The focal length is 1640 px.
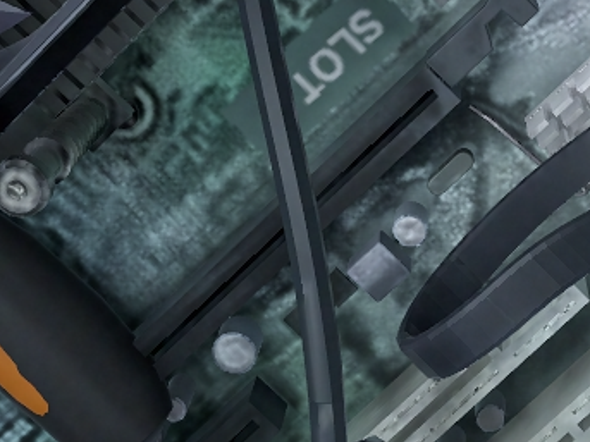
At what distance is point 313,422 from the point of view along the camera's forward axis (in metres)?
0.210

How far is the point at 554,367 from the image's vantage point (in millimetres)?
294

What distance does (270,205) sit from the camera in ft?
0.936

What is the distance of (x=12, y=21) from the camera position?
21.6 cm

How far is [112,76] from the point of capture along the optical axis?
11.28 inches

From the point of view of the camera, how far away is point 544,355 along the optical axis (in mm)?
293

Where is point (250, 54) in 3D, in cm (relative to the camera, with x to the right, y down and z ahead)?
(-0.6, -2.1, 20.8)

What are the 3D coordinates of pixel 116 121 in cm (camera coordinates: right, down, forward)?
(-2.9, -1.7, 27.5)

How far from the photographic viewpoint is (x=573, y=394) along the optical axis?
0.924ft

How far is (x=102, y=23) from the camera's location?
235mm

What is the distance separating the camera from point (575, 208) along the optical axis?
28.5cm

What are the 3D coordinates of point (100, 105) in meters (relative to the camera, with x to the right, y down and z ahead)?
(-0.031, -0.019, 0.274)
